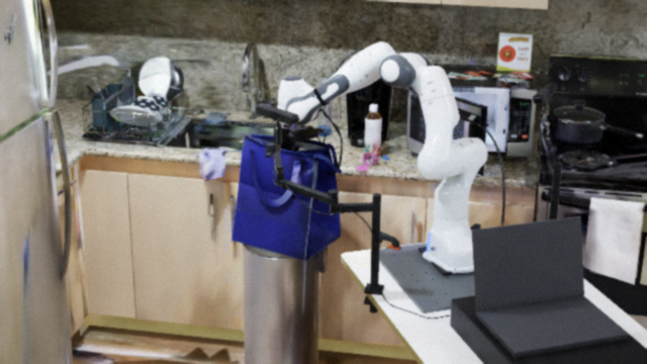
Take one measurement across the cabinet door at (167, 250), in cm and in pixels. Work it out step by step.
Real span ≈ 39.8 cm
Opposite edges: (132, 251), (225, 249)
Apparent span = √((225 − 132)² + (251 − 249)²) = 93 px
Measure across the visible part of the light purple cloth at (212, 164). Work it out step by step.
Real span ≈ 10.0 cm
Opposite edges: (199, 163), (225, 165)
Apparent span = √((225 − 199)² + (165 − 163)²) = 26 px
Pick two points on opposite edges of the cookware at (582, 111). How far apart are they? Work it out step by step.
Real span ≈ 19.8 cm
Opposite edges: (551, 111), (602, 111)
Apparent span = 602 − 551 = 51 px
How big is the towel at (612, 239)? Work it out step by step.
Real span ≈ 28.3 cm
Opposite edges: (609, 277), (617, 200)
Apparent span = √((617 − 609)² + (277 − 200)²) = 77 px
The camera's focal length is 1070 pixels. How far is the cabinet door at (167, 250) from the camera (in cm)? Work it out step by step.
Depth = focal length × real span ÷ apparent span = 1070 × 39.8 ÷ 93 = 457.9 cm
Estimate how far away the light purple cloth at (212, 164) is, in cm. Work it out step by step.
Depth = focal length × real span ÷ apparent span = 1070 × 10.0 ÷ 26 = 411.5 cm
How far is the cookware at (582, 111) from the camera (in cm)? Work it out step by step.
Depth = focal length × real span ÷ apparent span = 1070 × 19.8 ÷ 51 = 415.4 cm
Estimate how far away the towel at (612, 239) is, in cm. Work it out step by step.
Depth = focal length × real span ÷ apparent span = 1070 × 28.3 ÷ 77 = 393.3 cm
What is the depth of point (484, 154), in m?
3.438
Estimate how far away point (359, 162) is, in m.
4.123
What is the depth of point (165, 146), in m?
4.282
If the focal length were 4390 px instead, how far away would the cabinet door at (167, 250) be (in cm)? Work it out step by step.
Depth = focal length × real span ÷ apparent span = 4390 × 39.8 ÷ 93 = 1878.7 cm
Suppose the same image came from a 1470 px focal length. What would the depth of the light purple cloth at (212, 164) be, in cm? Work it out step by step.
Depth = focal length × real span ÷ apparent span = 1470 × 10.0 ÷ 26 = 565.4 cm
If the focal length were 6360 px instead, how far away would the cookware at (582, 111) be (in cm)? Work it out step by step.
Depth = focal length × real span ÷ apparent span = 6360 × 19.8 ÷ 51 = 2469.2 cm
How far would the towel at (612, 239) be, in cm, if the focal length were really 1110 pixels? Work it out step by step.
Depth = focal length × real span ÷ apparent span = 1110 × 28.3 ÷ 77 = 408.0 cm
